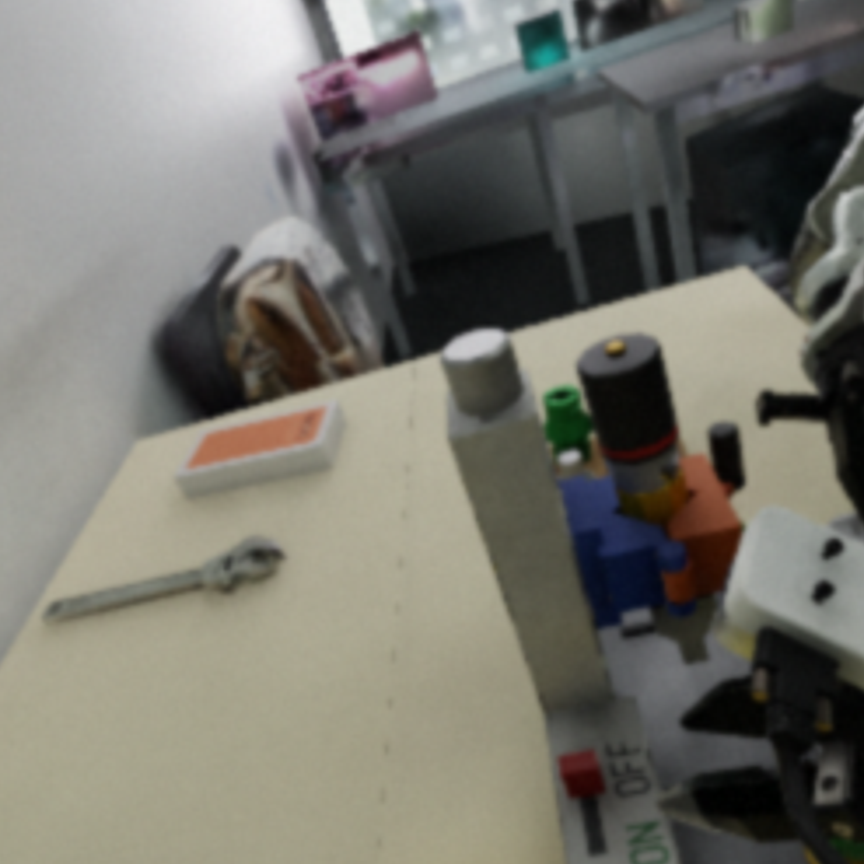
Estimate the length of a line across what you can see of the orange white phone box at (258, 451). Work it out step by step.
Real span ≈ 18.9 cm
Edges: (178, 470), (342, 432)
Span in pixels = sqrt((342 - 178)^2 + (470 - 432)^2) = 168 px
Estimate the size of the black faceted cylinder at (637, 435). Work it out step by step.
Real span ≈ 6.9 cm
Edges: (613, 335), (652, 492)
Span in pixels = sqrt((652 - 613)^2 + (492 - 335)^2) = 162 px
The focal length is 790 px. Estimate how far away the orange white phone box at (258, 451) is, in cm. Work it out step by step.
Depth = focal length * real span / span in pixels = 790 * 18.9 / 168 = 88.9 cm
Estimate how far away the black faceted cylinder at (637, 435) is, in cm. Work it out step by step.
Depth = focal length * real span / span in pixels = 790 * 6.9 / 162 = 33.6 cm
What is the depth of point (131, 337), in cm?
115.8
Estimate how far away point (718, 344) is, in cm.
79.2
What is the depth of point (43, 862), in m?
0.52
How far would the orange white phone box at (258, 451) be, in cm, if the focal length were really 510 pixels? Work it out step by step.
Depth = focal length * real span / span in pixels = 510 * 18.9 / 168 = 57.4 cm
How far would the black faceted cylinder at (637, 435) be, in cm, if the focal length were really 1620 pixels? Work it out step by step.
Depth = focal length * real span / span in pixels = 1620 * 6.9 / 162 = 69.0 cm
